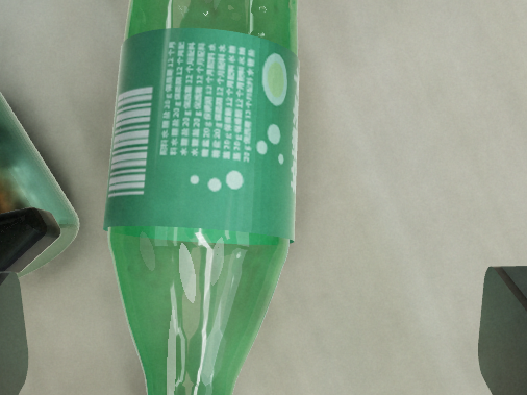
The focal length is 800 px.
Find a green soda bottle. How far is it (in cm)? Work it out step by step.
Position in the image: (226, 231)
Opposite edges: (106, 191), (295, 200)
Apparent span = √((295 - 106)² + (200 - 191)²) = 189 px
Real span ≈ 5.9 cm
Distance from the camera = focal length · real span / apparent span = 800 · 5.9 / 189 = 25.0 cm
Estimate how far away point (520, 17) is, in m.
0.280
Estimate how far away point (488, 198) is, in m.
0.278
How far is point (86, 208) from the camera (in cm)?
30.2
